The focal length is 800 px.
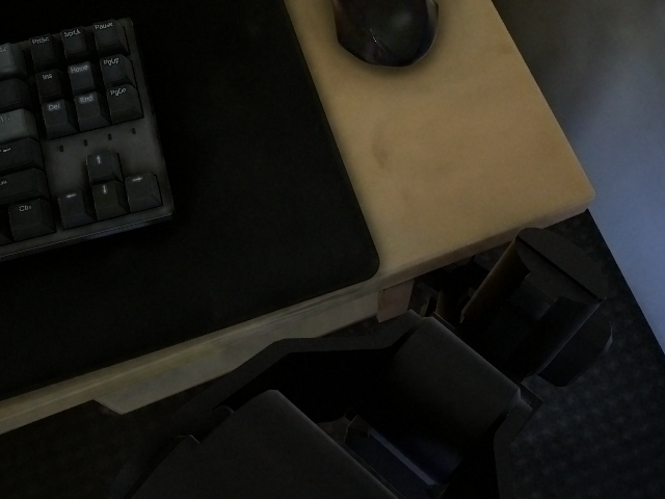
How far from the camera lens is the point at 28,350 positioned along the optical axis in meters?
0.455

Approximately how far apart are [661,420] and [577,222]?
0.328 meters

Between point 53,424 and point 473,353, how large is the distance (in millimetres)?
1080

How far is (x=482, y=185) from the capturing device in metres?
0.486

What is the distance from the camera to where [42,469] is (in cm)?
117.8

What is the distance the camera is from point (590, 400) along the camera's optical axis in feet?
3.908

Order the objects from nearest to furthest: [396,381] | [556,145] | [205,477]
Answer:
[205,477] → [396,381] → [556,145]

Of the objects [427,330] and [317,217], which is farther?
[317,217]

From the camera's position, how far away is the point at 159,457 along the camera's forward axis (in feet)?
0.560

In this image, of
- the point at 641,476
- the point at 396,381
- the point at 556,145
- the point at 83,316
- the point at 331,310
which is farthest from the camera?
the point at 641,476

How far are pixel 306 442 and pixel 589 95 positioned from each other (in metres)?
1.069

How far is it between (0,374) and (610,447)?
95.5 cm

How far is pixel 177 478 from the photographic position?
0.551ft

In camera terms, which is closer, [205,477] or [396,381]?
[205,477]

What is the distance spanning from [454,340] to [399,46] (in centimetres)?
29.4

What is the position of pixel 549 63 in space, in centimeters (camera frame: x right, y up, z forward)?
(33.5, 28.7, 123.8)

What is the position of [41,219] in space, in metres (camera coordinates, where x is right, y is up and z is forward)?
(-0.163, 0.017, 0.451)

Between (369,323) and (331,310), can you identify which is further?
(369,323)

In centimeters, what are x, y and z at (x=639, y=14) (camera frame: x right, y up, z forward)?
(36.7, 28.2, 95.6)

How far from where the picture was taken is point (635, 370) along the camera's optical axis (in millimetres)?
1205

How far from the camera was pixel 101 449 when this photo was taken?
118.6cm

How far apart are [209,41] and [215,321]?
0.617 ft

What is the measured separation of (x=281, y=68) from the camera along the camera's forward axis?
0.513 m
